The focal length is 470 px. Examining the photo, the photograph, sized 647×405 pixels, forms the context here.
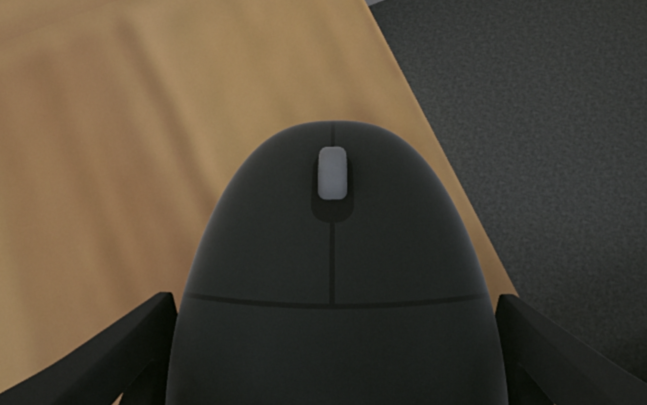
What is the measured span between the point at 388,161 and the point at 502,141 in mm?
957

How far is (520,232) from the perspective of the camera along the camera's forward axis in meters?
0.939

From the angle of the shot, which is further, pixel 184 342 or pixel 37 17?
pixel 37 17

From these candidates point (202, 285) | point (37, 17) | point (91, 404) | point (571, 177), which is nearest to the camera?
point (91, 404)

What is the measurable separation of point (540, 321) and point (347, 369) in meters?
0.038

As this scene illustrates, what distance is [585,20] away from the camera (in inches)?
41.45

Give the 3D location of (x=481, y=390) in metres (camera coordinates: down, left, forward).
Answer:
(0.033, -0.027, 0.082)

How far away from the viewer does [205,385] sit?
81mm

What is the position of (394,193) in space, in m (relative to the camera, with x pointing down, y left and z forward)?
(-0.002, -0.015, 0.099)

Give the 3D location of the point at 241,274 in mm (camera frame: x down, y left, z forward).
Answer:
(14, 15, 88)

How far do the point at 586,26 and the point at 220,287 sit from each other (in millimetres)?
1199

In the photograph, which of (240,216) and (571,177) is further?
(571,177)

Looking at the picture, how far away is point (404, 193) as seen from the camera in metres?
0.100

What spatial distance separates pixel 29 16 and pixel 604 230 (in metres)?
1.002

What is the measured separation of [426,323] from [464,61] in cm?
105.2

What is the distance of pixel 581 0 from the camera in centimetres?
106.6

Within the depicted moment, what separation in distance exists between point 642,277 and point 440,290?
101.8 centimetres

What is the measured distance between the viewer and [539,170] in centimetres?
96.9

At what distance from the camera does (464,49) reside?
104.5 centimetres

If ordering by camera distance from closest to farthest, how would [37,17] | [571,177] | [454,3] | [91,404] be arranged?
[91,404] < [37,17] < [571,177] < [454,3]

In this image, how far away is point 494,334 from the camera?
0.093m

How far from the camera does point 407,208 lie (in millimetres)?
97

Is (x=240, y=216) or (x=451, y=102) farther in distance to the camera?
(x=451, y=102)
